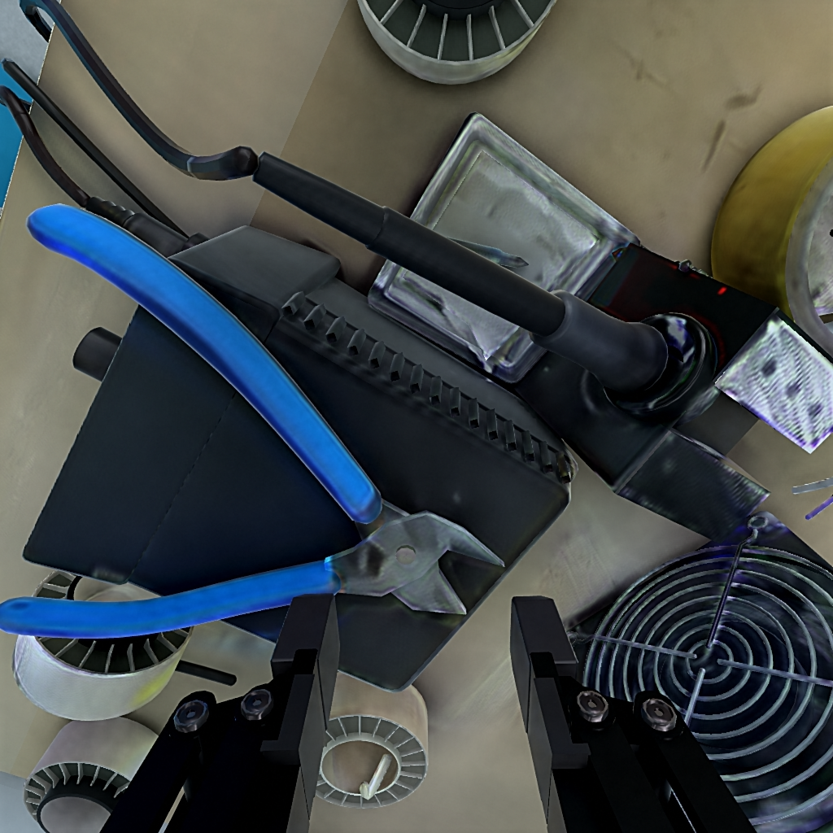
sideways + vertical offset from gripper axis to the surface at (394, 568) left 0.8 centimetres, down 1.7 centimetres
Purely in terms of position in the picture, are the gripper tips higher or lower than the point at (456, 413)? lower
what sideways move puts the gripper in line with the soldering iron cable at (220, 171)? left 4.1 centimetres
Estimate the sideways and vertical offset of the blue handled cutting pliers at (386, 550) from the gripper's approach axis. left 1.0 centimetres, down 1.1 centimetres
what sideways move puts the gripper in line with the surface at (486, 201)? right 2.3 centimetres
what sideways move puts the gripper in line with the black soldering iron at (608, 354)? right 5.4 centimetres
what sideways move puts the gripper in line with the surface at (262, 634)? left 5.3 centimetres
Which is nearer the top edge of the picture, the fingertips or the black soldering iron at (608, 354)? the black soldering iron at (608, 354)
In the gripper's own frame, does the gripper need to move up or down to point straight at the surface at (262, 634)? down
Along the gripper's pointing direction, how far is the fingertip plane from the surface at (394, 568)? roughly 4.3 centimetres
